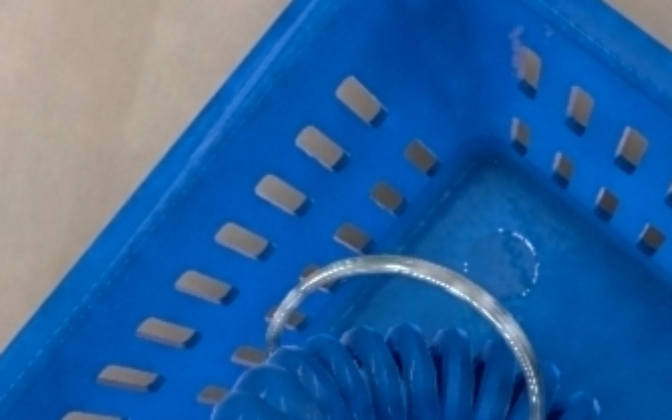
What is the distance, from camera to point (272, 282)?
0.157m

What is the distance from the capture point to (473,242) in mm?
176

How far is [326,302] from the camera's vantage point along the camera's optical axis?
0.572 ft

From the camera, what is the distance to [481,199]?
0.176 metres

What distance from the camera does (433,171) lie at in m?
0.174

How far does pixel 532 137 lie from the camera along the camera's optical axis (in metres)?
0.160

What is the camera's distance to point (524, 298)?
174 mm

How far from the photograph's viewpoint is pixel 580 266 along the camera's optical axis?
17.3 cm

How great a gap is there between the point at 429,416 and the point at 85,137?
10.7 cm

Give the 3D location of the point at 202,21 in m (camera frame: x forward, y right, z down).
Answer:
(0.194, -0.021, -0.030)

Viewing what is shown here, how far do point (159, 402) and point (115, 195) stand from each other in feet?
0.157

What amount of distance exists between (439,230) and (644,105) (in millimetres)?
59

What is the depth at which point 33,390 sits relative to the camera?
131mm

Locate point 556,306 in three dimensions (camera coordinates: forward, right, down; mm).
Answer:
(173, 30, 13)

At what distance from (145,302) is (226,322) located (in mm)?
20

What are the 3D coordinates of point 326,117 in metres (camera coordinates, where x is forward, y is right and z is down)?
(0.140, -0.001, -0.010)

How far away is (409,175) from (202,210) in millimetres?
42

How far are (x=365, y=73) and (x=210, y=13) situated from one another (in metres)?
0.061
